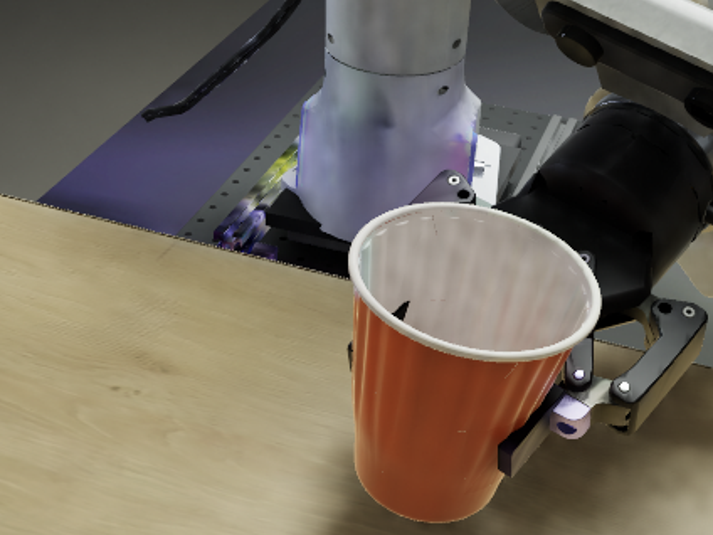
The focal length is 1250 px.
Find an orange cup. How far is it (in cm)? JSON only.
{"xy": [446, 389], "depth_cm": 46.8}
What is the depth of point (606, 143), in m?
0.549
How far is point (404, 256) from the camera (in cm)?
52.5
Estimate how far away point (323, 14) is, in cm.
151.7
